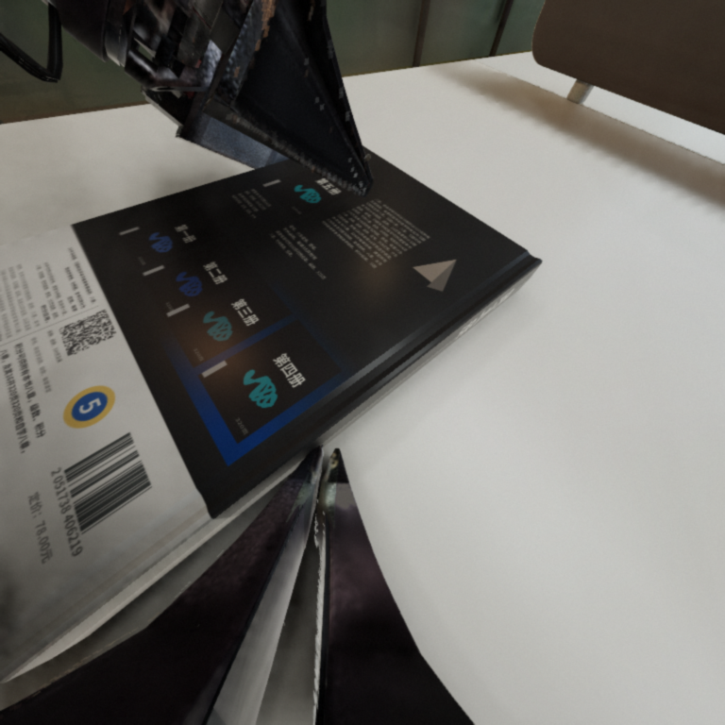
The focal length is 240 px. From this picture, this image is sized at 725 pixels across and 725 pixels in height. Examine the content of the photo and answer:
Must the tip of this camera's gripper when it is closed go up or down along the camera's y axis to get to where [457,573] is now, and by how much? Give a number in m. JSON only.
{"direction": "down", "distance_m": 0.039}

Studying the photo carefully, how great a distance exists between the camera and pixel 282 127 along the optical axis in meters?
0.101

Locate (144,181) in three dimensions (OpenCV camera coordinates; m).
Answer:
(-0.174, -0.145, 0.196)

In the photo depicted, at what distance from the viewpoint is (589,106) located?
34.1 cm

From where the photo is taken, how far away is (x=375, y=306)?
0.117 metres

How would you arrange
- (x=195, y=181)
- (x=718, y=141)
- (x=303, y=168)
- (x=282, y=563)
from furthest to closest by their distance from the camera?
1. (x=718, y=141)
2. (x=195, y=181)
3. (x=303, y=168)
4. (x=282, y=563)

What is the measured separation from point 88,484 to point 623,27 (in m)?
0.612

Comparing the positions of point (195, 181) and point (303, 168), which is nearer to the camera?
point (303, 168)

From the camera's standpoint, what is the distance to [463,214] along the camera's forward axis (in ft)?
0.515

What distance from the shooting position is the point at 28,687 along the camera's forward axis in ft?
0.238

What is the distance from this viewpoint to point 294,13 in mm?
86

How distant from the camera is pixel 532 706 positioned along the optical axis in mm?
77

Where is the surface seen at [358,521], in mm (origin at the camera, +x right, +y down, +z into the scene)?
(-1, 44, 68)

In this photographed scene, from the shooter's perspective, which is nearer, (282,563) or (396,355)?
(282,563)

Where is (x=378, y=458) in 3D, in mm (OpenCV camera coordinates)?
(7, 43, 108)

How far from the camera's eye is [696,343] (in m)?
0.150

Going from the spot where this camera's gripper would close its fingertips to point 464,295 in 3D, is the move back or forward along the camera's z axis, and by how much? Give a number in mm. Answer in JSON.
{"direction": "forward", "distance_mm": 22}

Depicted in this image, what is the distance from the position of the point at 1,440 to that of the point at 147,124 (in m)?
0.320

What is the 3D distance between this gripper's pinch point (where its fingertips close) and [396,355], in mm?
52

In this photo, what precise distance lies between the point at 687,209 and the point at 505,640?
373 mm

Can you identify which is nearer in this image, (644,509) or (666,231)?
(644,509)

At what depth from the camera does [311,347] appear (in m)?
0.104

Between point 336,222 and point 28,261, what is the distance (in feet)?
0.499

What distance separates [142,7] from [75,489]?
176 millimetres

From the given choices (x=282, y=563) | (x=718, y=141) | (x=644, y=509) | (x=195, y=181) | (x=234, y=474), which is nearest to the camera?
(x=282, y=563)

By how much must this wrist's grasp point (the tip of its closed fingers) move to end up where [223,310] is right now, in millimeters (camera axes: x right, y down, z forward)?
(-48, -63, 9)

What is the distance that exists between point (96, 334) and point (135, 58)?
114 mm
